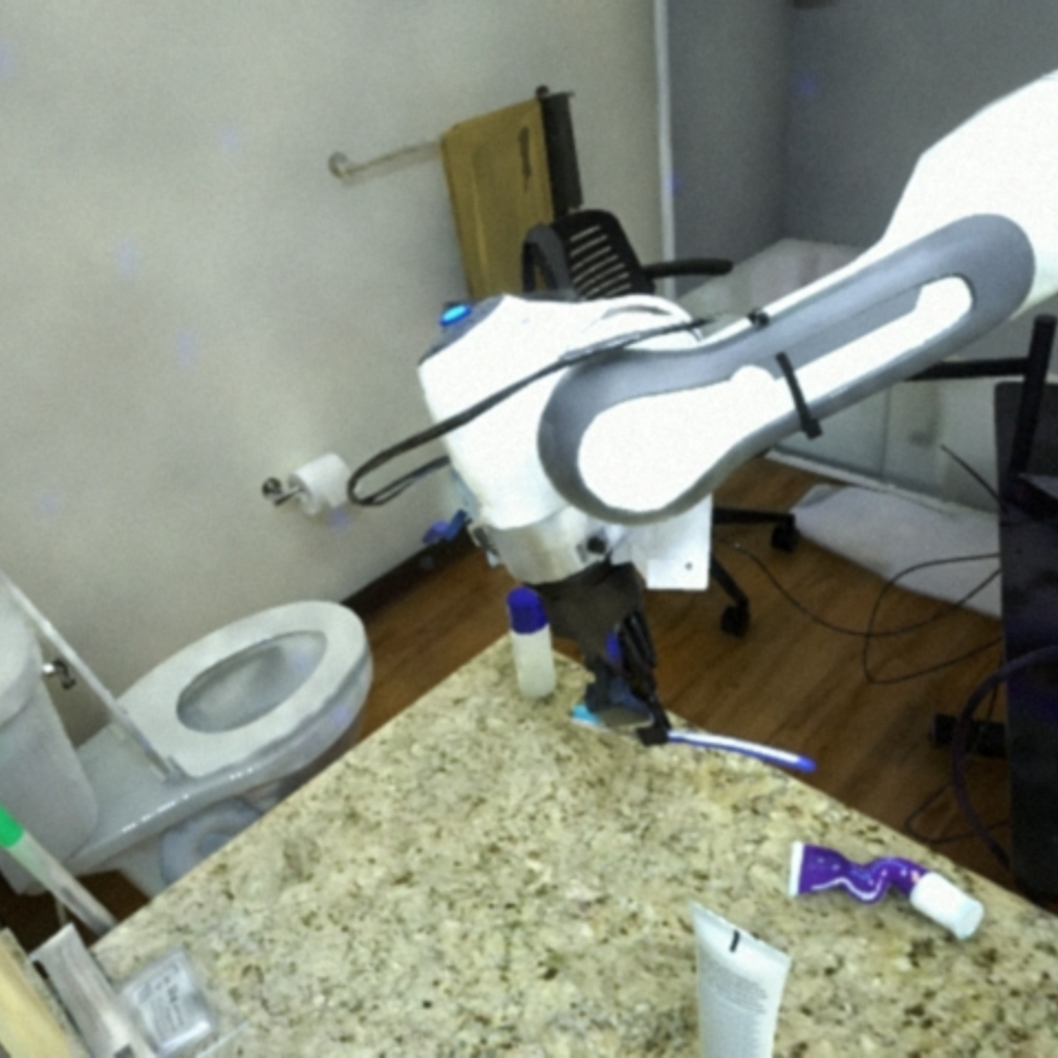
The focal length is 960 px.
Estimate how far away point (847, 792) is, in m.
1.82
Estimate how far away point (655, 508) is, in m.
0.51
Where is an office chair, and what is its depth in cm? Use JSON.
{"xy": [545, 247], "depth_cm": 202.7}
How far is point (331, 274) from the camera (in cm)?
208.7
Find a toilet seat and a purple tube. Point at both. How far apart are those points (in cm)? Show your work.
Toilet seat: at (155, 717), depth ≈ 165.6 cm
Purple tube: at (871, 884), depth ≈ 71.7 cm
Difference in the image plane ≈ 84.1 cm
Depth difference = 165.6 - 71.7 = 93.9 cm
Total distance = √(difference in the image plane² + depth difference²) = √(84.1² + 93.9²) = 126.1 cm
